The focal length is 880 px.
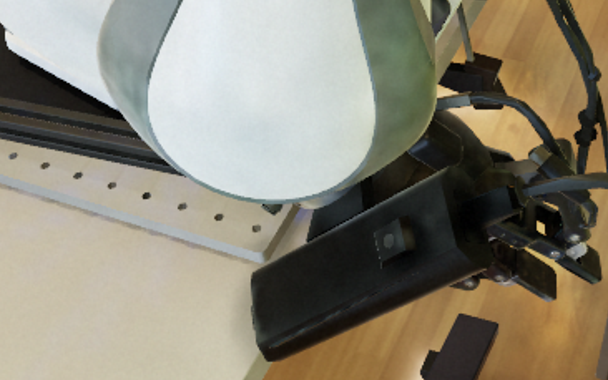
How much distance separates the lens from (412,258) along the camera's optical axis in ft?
1.127

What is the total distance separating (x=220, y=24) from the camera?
22.6 cm

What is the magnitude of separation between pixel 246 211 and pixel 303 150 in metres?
0.286

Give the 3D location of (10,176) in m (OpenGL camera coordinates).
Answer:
(-0.183, 0.009, -0.577)

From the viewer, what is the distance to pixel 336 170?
0.842 feet

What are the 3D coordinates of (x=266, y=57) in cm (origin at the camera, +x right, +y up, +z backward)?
(-0.9, 3.4, -22.9)

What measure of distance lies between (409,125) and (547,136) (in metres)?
0.134

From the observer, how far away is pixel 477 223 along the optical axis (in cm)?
33.3

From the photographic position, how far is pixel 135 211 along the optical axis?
21.39 inches

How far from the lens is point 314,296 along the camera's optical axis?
385 millimetres

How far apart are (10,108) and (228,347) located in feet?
0.756

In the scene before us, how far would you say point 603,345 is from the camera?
1242 millimetres

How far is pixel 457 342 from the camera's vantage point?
1.354 m

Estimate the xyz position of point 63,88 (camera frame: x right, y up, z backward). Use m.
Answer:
(-0.162, 0.069, -0.621)

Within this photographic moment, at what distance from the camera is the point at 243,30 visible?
0.741 ft

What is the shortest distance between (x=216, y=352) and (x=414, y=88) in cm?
27.8
